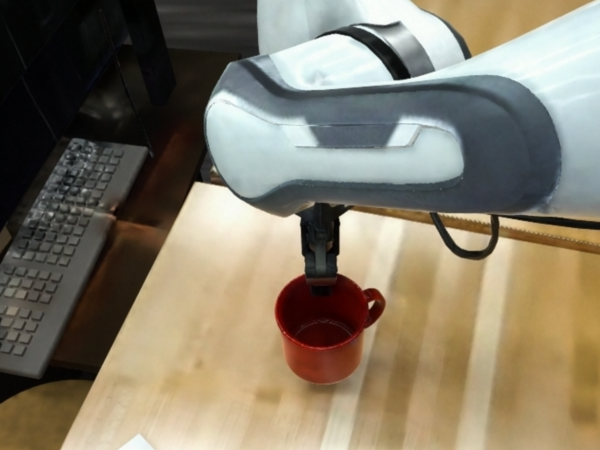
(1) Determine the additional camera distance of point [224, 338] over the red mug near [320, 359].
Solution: About 13.1 cm.
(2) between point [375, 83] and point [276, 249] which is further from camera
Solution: Point [276, 249].
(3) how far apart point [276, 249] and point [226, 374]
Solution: About 17.5 cm.
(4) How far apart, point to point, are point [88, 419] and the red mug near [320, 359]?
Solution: About 26.2 cm.
